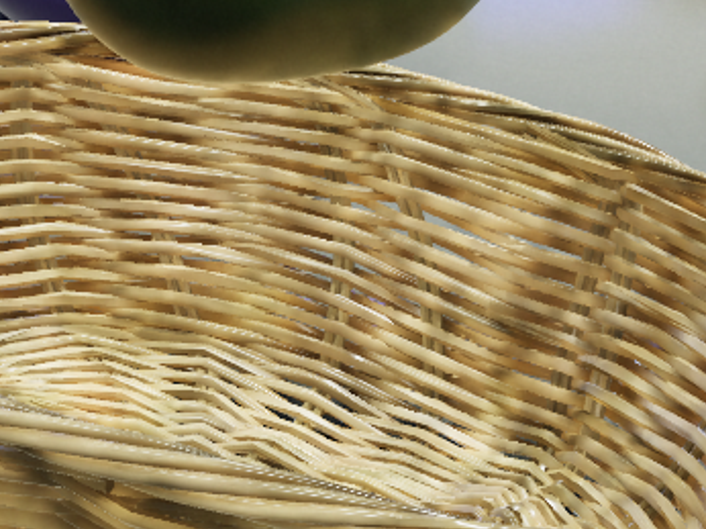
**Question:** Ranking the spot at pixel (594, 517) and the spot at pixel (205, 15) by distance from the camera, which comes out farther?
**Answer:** The spot at pixel (594, 517)

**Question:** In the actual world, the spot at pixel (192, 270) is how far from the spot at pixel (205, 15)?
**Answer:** 156 mm

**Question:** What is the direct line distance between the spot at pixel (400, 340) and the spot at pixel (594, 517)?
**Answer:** 57 mm

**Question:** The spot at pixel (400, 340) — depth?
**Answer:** 377 mm

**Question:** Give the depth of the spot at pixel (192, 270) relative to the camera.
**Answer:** 382 mm

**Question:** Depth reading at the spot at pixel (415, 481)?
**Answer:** 353 mm

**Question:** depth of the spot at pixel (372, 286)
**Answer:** 380 mm

